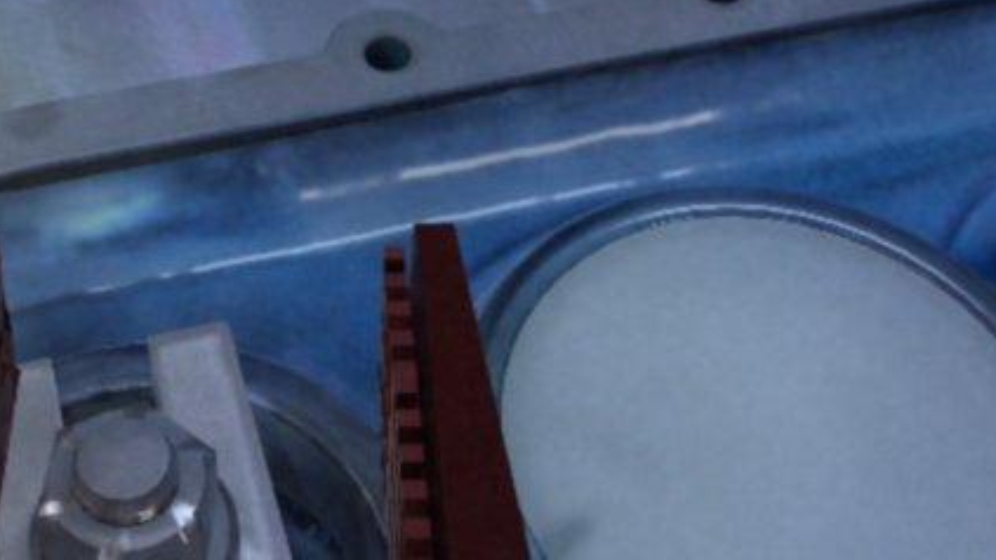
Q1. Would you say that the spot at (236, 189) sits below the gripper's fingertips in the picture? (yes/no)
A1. No.

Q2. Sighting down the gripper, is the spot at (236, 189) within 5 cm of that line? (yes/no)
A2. no

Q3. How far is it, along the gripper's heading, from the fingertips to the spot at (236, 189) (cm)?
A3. 13.3 cm.

